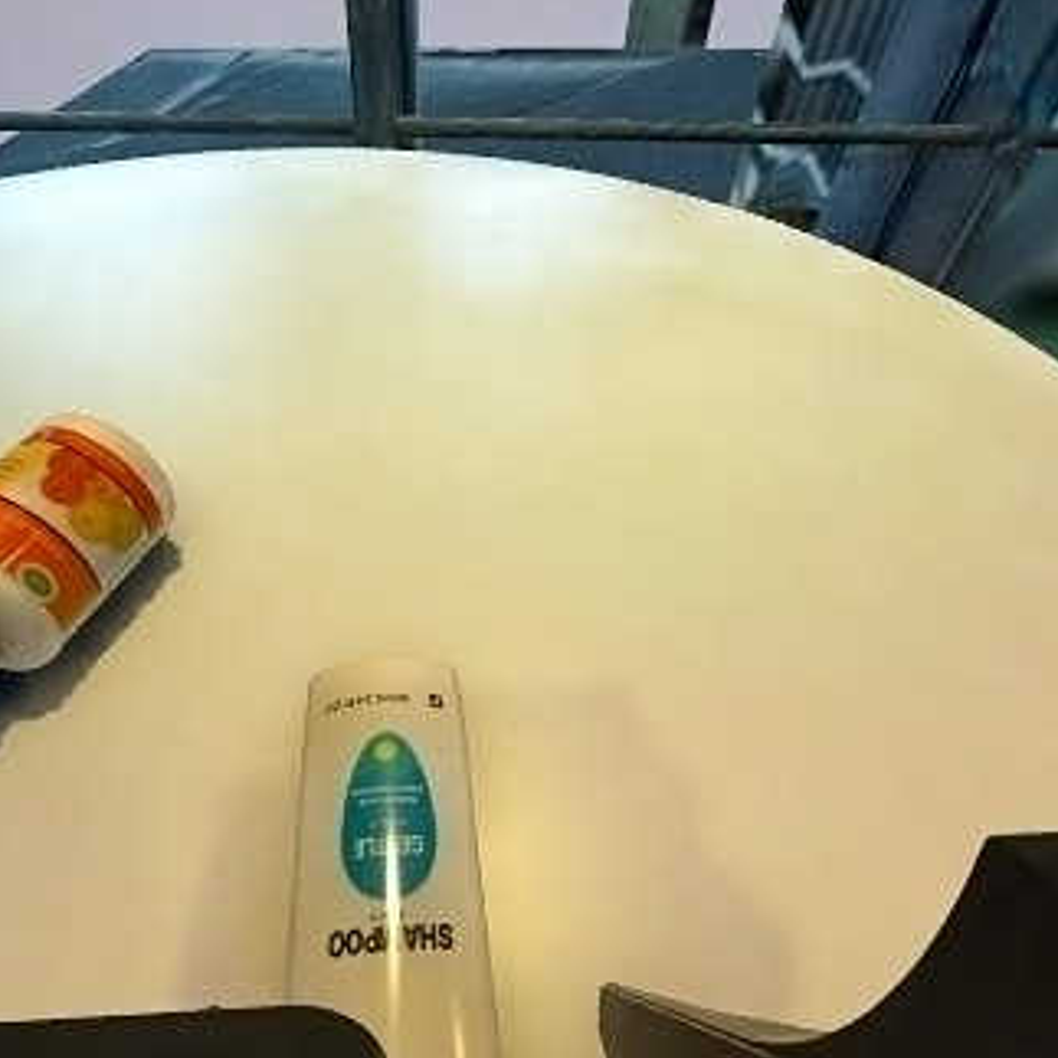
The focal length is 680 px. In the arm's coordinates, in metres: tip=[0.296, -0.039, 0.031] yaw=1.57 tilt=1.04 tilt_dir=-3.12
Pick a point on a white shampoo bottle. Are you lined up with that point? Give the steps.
White shampoo bottle: at (358, 810)
Spot straight below the gripper: (419, 1040)
Offset right in the image ≈ -0.013 m
Offset up in the image ≈ 0.042 m
Image right, in the arm's axes = (cos(yaw), sin(yaw)) = (cos(1.57), sin(1.57)) = (0.001, 1.000)
Image up, in the arm's axes = (-sin(yaw), cos(yaw)) = (-1.000, 0.001)
Move = offset right * image right + offset up * image up = -0.013 * (0.001, 1.000) + 0.042 * (-1.000, 0.001) = (-0.042, -0.013) m
Target = tip + move = (0.296, -0.039) + (-0.042, -0.013) = (0.254, -0.052) m
Distance to move = sqrt((-0.042)^2 + (-0.013)^2) = 0.044 m
Lined up (within 0.02 m)? 0.044 >= 0.02, so no
